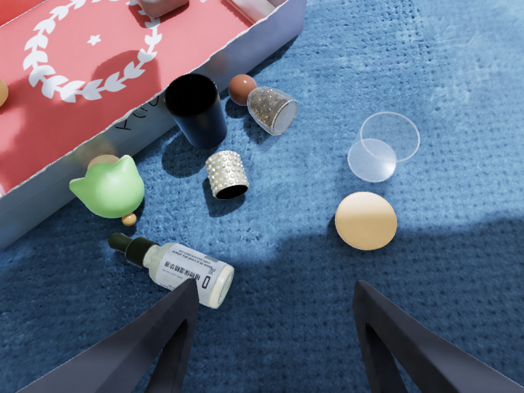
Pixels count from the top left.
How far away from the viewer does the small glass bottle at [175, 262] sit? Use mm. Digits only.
159

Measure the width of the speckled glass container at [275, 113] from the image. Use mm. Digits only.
39

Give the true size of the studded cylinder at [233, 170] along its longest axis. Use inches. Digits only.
1.4

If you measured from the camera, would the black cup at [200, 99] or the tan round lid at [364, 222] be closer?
tan round lid

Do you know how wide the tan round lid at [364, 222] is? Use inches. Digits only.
1.5

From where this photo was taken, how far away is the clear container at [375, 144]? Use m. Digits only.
0.205

